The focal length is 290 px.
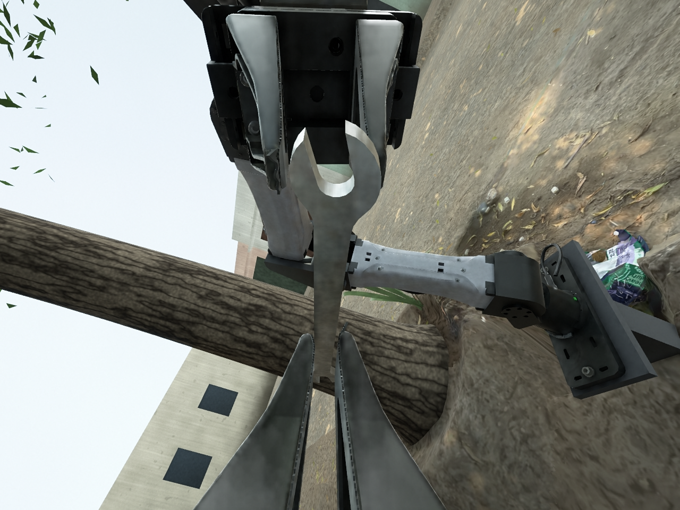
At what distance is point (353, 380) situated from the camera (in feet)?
0.243

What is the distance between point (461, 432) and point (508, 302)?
412 mm

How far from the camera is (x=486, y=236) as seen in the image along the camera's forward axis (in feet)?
4.641

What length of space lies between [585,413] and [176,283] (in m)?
0.941

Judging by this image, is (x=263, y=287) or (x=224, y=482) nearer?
(x=224, y=482)

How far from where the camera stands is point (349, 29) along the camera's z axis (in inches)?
4.86

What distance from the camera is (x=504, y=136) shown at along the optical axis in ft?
5.073

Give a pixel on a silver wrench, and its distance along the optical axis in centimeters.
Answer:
[358, 191], 4.5 centimeters

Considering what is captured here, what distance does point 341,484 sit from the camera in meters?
0.078

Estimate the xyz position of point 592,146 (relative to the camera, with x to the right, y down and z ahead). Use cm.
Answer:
(86.8, -37.4, 100.4)

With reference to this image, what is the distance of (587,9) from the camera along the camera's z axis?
4.100ft

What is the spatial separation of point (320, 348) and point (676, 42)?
1.388 m

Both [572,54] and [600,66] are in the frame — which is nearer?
[600,66]

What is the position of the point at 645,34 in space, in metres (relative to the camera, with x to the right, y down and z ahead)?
(0.997, -0.718, 0.950)

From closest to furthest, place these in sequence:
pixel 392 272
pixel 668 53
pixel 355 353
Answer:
pixel 355 353, pixel 392 272, pixel 668 53

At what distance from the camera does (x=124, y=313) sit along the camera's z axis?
76.2cm

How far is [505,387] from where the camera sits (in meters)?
0.616

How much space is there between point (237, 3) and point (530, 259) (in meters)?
0.415
